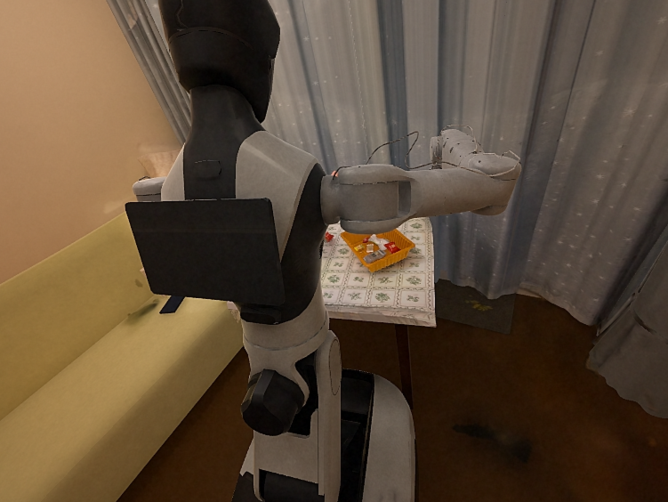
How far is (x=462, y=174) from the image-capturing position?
1.821 feet

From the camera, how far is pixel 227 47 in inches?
16.98

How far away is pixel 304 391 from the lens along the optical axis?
0.699m

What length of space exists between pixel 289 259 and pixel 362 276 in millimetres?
608

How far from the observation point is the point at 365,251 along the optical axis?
1222mm

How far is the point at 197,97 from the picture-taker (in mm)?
469

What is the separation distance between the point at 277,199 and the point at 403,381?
3.529 ft

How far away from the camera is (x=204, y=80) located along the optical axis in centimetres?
45.1

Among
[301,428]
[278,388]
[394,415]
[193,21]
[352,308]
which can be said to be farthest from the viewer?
[301,428]

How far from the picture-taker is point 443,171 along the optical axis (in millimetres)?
553

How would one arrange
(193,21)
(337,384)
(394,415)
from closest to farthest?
(193,21) → (337,384) → (394,415)

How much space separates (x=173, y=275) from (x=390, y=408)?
938mm

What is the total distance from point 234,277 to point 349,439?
0.924 meters

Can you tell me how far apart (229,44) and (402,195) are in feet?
1.246

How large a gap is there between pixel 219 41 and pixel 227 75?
0.043 m

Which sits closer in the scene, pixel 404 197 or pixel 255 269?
pixel 255 269

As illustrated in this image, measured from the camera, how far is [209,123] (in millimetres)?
473

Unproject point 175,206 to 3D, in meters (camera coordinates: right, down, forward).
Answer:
(-0.249, -0.071, 0.450)

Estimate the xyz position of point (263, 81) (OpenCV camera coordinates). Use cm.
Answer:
(-12.3, -29.7, 50.2)

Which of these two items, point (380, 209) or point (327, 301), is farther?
point (327, 301)

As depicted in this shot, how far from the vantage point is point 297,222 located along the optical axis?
499 millimetres

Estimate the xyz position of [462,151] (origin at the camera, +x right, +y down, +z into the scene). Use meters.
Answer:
(0.328, -0.252, 0.731)

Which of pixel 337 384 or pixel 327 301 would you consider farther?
pixel 327 301
